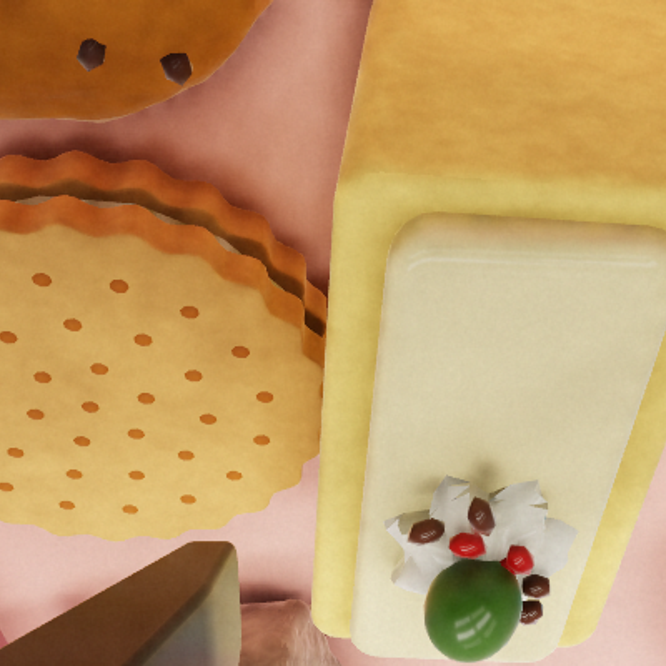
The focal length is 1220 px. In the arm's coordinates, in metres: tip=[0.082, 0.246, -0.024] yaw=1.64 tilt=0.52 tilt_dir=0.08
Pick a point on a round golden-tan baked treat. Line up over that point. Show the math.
Round golden-tan baked treat: pixel (69, 322)
Where the gripper would land: (512, 565)
Offset right in the image ≈ -0.042 m
Offset up in the image ≈ 0.010 m
Image right, in the arm's axes = (cos(yaw), sin(yaw)) = (cos(1.64), sin(1.64)) = (-0.069, 0.998)
Image up, in the arm's axes = (-sin(yaw), cos(yaw)) = (-0.998, -0.069)
Move = offset right × image right + offset up × image up = -0.042 × (-0.069, 0.998) + 0.010 × (-0.998, -0.069) = (-0.007, -0.043) m
New position = tip + move = (0.082, 0.246) + (-0.007, -0.043) = (0.075, 0.203) m
Length of the move = √((-0.007)² + (-0.043)²) = 0.044 m
Lined up already (within 0.02 m)? 0.044 ≥ 0.02, so no
